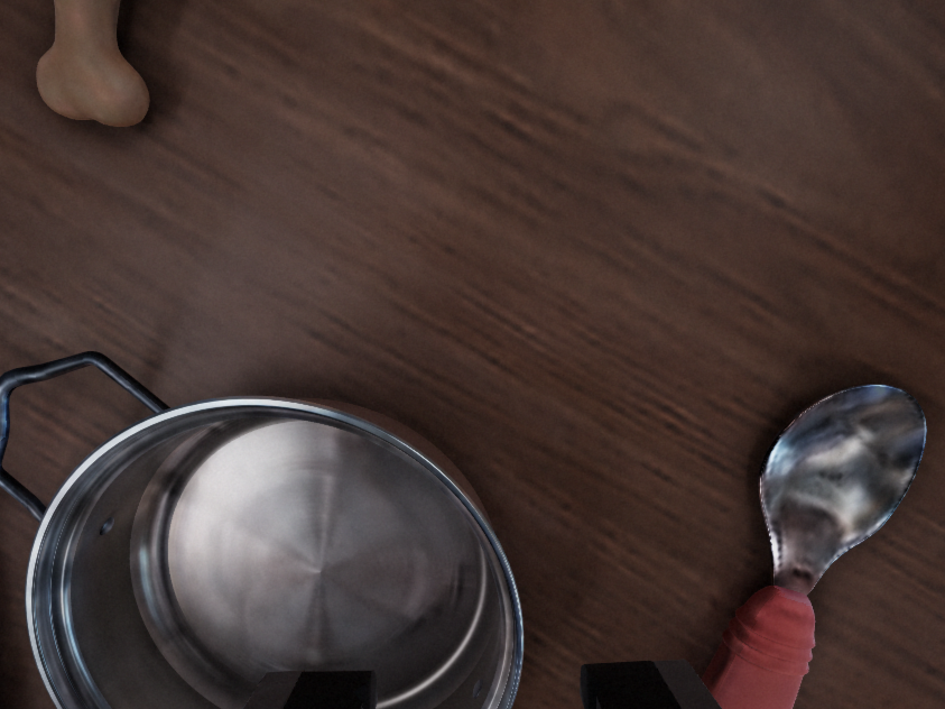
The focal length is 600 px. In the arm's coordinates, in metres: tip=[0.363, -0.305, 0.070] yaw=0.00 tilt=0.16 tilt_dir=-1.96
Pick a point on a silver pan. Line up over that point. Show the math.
Silver pan: pixel (177, 507)
Spot straight below the gripper: (489, 533)
Gap right in the picture ≈ -0.077 m
Gap up in the picture ≈ 0.004 m
Picture right, in the arm's axes = (cos(yaw), sin(yaw)) = (cos(0.00), sin(0.00)) = (1.000, 0.000)
Picture up, in the arm's axes = (-sin(yaw), cos(yaw)) = (0.000, 1.000)
Move = gap right × picture right + gap up × picture up = -0.077 × (1.000, 0.000) + 0.004 × (0.000, 1.000) = (-0.077, 0.004) m
Goal = tip + move = (0.363, -0.305) + (-0.077, 0.004) = (0.286, -0.301) m
Distance to move = √((-0.077)² + 0.004²) = 0.077 m
Already lined up (within 0.02 m)? 0.077 ≥ 0.02, so no
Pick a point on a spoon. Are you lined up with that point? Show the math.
Spoon: pixel (836, 498)
Spot straight below the gripper: (489, 533)
Gap right in the picture ≈ 0.081 m
Gap up in the picture ≈ 0.009 m
Picture right, in the arm's axes = (cos(yaw), sin(yaw)) = (cos(0.00), sin(0.00)) = (1.000, 0.000)
Picture up, in the arm's axes = (-sin(yaw), cos(yaw)) = (0.000, 1.000)
Move = gap right × picture right + gap up × picture up = 0.081 × (1.000, 0.000) + 0.009 × (0.000, 1.000) = (0.081, 0.009) m
Goal = tip + move = (0.363, -0.305) + (0.081, 0.009) = (0.444, -0.296) m
Distance to move = √(0.081² + 0.009²) = 0.081 m
Lined up (within 0.02 m)? 0.081 ≥ 0.02, so no
